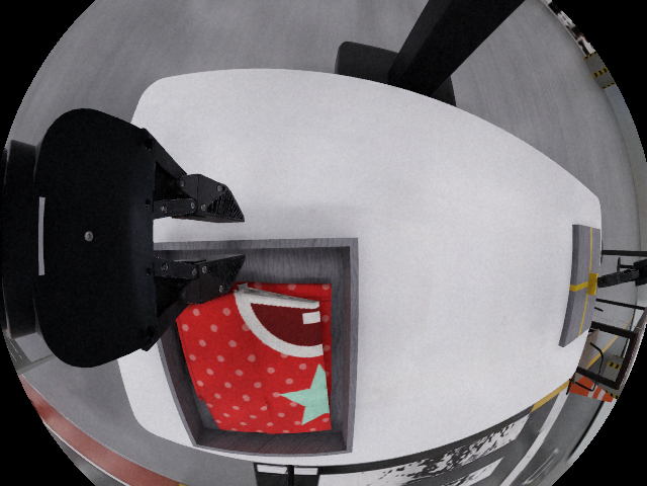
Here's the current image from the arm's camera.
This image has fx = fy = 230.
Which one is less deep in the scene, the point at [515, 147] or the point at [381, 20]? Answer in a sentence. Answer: The point at [515, 147] is nearer the lens.
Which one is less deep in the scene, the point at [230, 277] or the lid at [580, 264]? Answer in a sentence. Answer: The point at [230, 277] is nearer the lens.
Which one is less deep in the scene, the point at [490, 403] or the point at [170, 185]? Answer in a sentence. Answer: The point at [170, 185] is nearer the lens.
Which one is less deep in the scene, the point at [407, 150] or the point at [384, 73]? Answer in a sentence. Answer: The point at [407, 150] is nearer the lens.
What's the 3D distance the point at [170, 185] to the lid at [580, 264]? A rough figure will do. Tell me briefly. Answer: Around 0.72 metres, point to point.
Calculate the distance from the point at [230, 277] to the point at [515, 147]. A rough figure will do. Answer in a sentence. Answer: My estimate is 0.47 metres.
